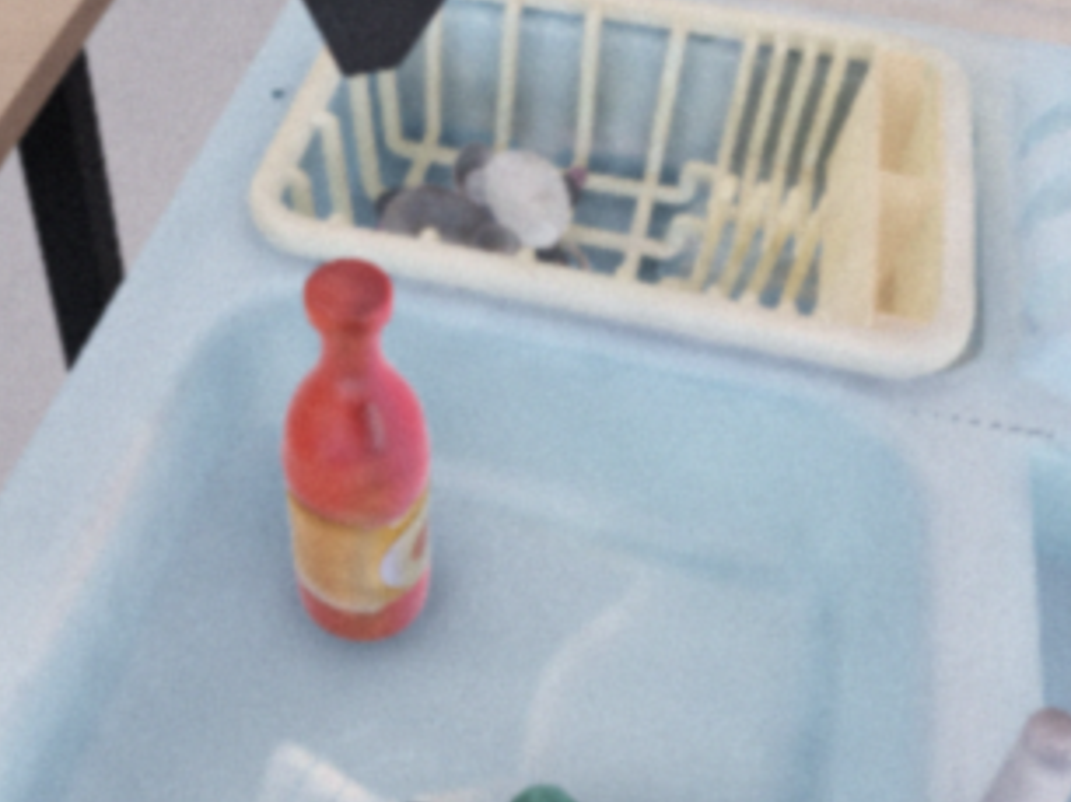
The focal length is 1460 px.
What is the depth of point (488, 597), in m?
0.367
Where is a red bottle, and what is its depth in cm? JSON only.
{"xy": [355, 576], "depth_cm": 33.5}
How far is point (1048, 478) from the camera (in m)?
0.337
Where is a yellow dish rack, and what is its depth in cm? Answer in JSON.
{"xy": [904, 253], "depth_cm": 41.2}
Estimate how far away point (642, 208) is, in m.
0.458
